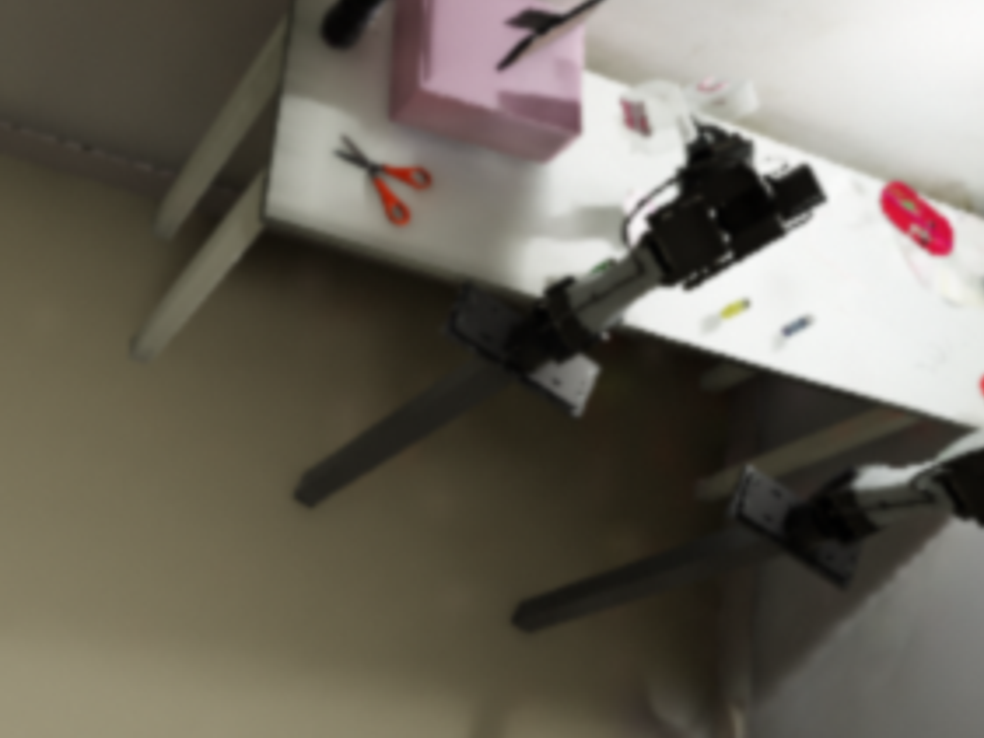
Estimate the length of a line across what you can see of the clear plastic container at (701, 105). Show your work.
Real size: about 16.0 cm
Edge pixels: (627, 124), (752, 93)
Size in the image = sqrt((752 - 627)^2 + (124 - 93)^2) = 129 px
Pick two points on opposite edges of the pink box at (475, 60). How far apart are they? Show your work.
Real size: about 24.9 cm
Edge pixels: (392, 37), (581, 91)
Size in the image = sqrt((581 - 392)^2 + (91 - 37)^2) = 197 px
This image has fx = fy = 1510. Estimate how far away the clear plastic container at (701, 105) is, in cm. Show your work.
Distance from the camera = focal length * real size / size in the image = 1510 * 16.0 / 129 = 187.3 cm
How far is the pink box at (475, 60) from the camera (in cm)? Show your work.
Distance from the camera = focal length * real size / size in the image = 1510 * 24.9 / 197 = 190.9 cm
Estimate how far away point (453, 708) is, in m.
2.65
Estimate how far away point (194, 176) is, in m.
2.37
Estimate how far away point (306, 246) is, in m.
2.72
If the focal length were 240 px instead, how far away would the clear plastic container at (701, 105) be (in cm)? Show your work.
Distance from the camera = focal length * real size / size in the image = 240 * 16.0 / 129 = 29.8 cm
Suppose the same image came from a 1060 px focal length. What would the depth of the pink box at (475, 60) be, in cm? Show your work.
Distance from the camera = focal length * real size / size in the image = 1060 * 24.9 / 197 = 134.0 cm
